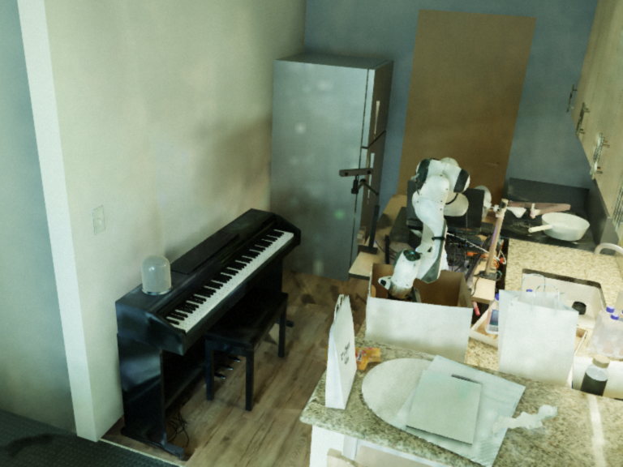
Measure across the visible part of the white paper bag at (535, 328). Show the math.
Real size: about 27.6 cm
Edges: (498, 324), (575, 333)
Size in pixels = sqrt((575 - 498)^2 + (333 - 324)^2) = 78 px
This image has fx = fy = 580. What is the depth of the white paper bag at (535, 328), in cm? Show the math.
Depth = focal length * real size / size in pixels = 580 * 27.6 / 78 = 205.2 cm
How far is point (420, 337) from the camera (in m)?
2.22
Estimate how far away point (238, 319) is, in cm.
319.2
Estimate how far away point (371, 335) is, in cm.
224.9
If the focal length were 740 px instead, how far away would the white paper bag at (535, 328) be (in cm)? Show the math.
Depth = focal length * real size / size in pixels = 740 * 27.6 / 78 = 261.8 cm
